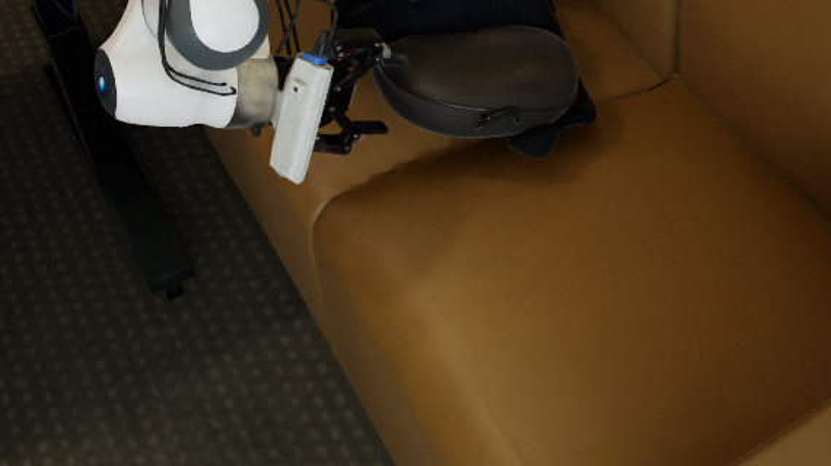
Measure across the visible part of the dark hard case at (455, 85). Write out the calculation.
Real size ≈ 23.4 cm
Edges: (380, 93), (578, 73)
Size in the image = sqrt((578 - 380)^2 + (93 - 73)^2) = 199 px
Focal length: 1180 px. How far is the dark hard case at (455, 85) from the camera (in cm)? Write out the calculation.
Depth = focal length * real size / size in the image = 1180 * 23.4 / 199 = 138.8 cm
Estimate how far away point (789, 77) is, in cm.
126.3
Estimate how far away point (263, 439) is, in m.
1.66
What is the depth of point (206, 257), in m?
1.90
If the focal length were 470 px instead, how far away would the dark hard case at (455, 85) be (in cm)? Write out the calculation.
Depth = focal length * real size / size in the image = 470 * 23.4 / 199 = 55.3 cm
